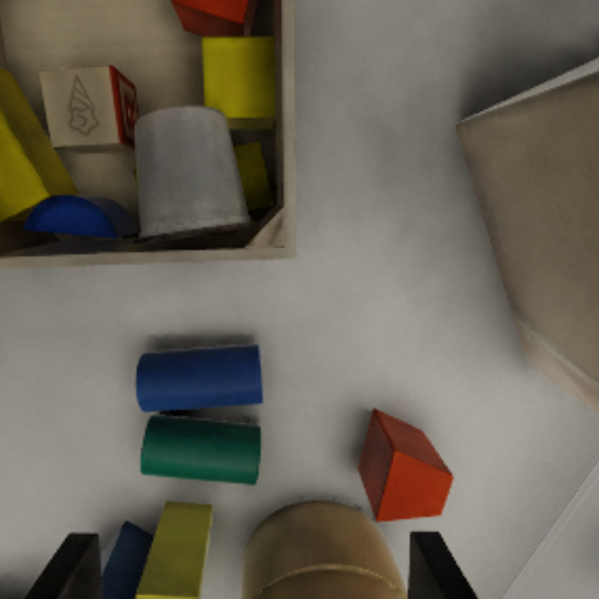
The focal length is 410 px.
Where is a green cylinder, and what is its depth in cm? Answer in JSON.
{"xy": [240, 455], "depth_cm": 21.0}
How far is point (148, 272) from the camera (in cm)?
21.5
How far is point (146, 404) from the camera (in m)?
0.200
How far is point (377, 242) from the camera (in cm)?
21.2
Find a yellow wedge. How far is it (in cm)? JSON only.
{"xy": [9, 158], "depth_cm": 16.9}
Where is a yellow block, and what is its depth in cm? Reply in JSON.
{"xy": [190, 526], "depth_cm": 23.0}
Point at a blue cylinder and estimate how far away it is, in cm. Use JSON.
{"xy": [156, 379], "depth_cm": 19.9}
